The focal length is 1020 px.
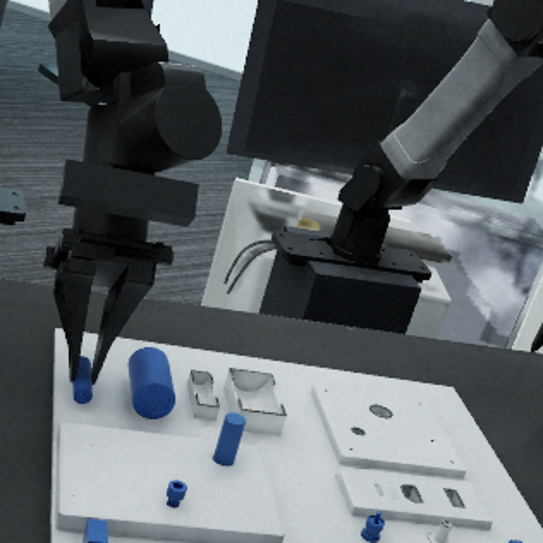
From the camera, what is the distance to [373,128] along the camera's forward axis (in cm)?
180.6

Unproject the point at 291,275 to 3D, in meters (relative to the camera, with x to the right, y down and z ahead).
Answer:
(0.024, 0.005, 1.256)

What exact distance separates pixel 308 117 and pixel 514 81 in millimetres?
723

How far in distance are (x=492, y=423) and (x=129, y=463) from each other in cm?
39.3

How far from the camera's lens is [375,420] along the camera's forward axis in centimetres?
86.4

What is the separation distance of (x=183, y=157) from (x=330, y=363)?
0.331 meters

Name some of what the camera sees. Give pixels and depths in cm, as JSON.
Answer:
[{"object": "blue short peg", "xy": [227, 452], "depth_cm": 72.7}, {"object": "large blue cylinder", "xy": [155, 373], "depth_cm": 78.8}]

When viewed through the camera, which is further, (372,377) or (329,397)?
(372,377)

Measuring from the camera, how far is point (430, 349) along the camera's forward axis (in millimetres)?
1066

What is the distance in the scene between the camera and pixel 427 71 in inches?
70.07

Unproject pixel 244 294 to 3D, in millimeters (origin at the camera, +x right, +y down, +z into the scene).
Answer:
(-46, 40, 1743)

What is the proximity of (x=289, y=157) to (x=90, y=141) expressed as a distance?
1076 mm

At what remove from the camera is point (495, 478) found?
845mm

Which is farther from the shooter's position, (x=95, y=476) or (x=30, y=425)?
(x=30, y=425)

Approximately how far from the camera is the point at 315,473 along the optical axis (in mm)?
780

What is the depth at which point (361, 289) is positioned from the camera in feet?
3.961

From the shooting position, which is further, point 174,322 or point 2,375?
point 174,322

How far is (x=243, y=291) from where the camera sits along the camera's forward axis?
174.0 centimetres
